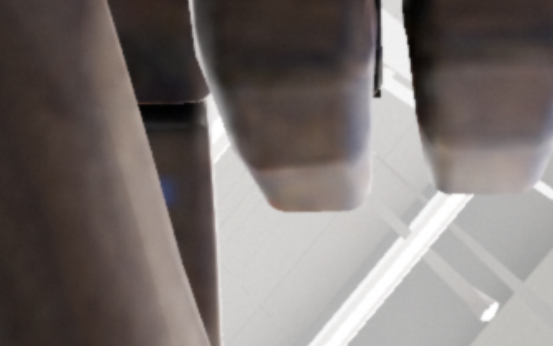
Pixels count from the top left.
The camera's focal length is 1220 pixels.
How far does the camera sit from the spot at pixel column 414, row 12 in millimeters? Return JSON. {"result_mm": 97}
what depth is the spot at pixel column 466, row 156 at
Use millimeters. Return JSON. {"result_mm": 119}
Say the depth of the spot at pixel column 101, row 42. Use millimeters. Return JSON. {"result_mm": 64}
what is distance of the spot at pixel column 138, row 58 to the camera
Use millimeters. Return JSON. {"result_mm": 152}
